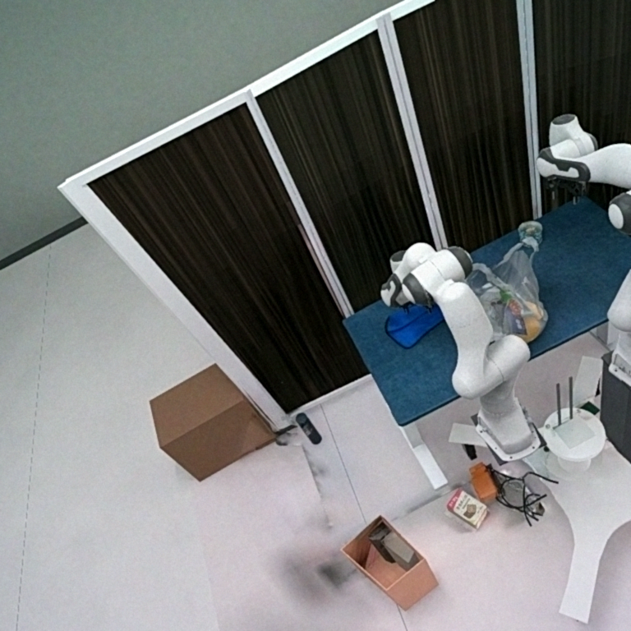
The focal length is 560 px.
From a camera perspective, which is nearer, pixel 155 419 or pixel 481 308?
pixel 481 308

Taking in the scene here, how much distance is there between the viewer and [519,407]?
6.077ft

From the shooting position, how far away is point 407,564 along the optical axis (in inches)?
86.81

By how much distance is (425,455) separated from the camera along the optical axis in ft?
8.84

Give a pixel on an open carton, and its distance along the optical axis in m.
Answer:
(371, 560), 2.467 m

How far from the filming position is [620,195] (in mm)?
1463

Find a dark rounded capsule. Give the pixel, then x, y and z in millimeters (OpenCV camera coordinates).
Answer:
(309,429), at (-32, 583, 2857)

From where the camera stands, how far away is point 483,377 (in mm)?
1634

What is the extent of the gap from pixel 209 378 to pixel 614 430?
190.8 centimetres

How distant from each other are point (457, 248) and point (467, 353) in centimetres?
31.0

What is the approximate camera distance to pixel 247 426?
9.618 feet

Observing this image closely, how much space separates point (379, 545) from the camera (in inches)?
90.16

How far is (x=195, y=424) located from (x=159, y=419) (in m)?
0.23

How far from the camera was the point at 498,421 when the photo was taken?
5.967ft

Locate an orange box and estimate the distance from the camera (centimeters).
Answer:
(484,486), 246.5 centimeters

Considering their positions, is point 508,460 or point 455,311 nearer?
point 455,311

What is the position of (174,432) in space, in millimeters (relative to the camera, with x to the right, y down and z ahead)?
(-709, 589, 2805)

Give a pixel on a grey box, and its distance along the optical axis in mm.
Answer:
(398, 546), 2185 mm

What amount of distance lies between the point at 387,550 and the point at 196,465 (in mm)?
1164

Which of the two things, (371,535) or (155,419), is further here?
(155,419)

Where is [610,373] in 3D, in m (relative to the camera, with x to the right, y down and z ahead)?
(1.048, 0.206, 1.978)
